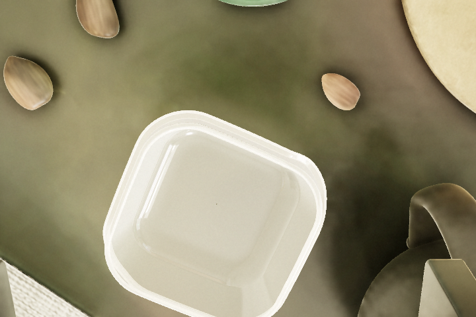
**whats the distance gripper tips -> the almond at <20, 72>**
I'd put it at 16.8cm.

**Teleop check — nudging the hand 31cm forward, would it still be short of the clear plastic tray at <155, 226>?**
no

**Is my end effector aligned on the point at <94, 39> inside 4cm?**
no

**In this wrist-cam shot, is the point at <414, 42> on the left or the right side of the fingers?**
Right for the point at <414, 42>.

